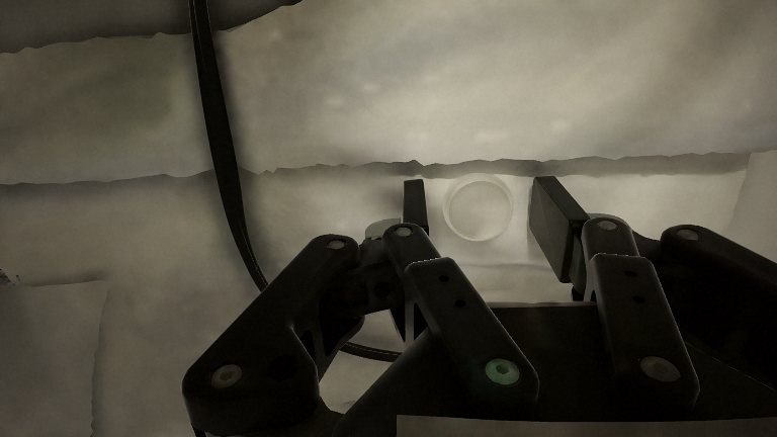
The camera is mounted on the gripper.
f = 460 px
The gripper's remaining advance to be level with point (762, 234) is 0.05 metres.
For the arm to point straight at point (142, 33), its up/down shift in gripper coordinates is 0.06 metres up.
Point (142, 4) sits 0.13 metres from the gripper's fingertips.
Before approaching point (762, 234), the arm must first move 0.16 metres to the right and 0.04 metres down.
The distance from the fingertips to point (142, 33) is 0.13 metres.
